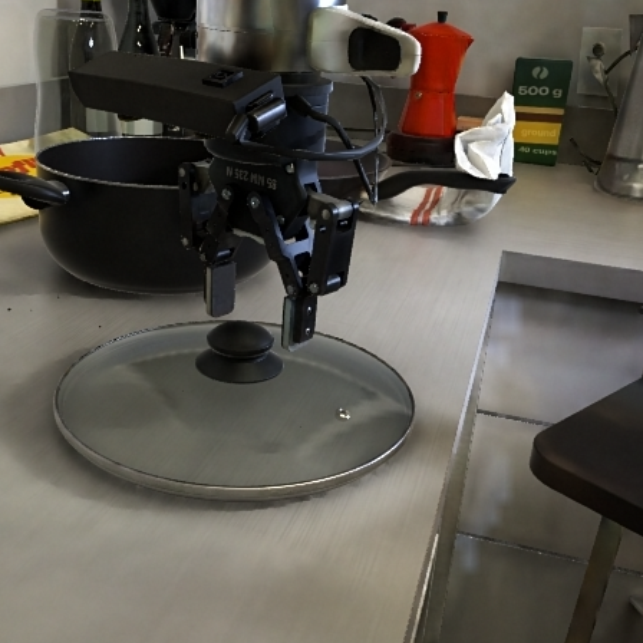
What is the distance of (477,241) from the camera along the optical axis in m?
1.007

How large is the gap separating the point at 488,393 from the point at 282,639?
29.59 inches

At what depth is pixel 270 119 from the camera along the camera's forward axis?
385 millimetres

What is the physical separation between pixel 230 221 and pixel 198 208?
0.121 feet

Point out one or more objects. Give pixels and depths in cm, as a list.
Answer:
- ground coffee package (538, 145): 149.4 cm
- red moka pot (439, 59): 137.3 cm
- glass lid (246, 414): 50.9 cm
- dark frying pan (393, 182): 101.4 cm
- wine bottle (137, 26): 132.3 cm

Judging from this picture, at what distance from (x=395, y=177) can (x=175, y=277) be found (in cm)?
38.5

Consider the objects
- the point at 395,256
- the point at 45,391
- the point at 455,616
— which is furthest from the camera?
the point at 455,616

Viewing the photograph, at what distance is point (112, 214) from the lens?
0.703 meters

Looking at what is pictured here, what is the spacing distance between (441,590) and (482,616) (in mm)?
70

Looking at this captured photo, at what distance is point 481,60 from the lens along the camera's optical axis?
1.533 metres

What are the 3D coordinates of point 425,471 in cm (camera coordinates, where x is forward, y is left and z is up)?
(51.6, -6.5, -9.4)

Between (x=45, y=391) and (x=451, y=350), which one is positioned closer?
(x=45, y=391)

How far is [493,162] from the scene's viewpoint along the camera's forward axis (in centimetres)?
93.7

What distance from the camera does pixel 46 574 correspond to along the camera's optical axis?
40.2cm

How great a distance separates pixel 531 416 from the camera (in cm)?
108.1

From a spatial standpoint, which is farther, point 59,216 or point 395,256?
point 395,256

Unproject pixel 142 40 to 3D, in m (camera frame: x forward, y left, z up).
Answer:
(1.328, 0.292, 0.458)

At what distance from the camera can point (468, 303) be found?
80.2cm
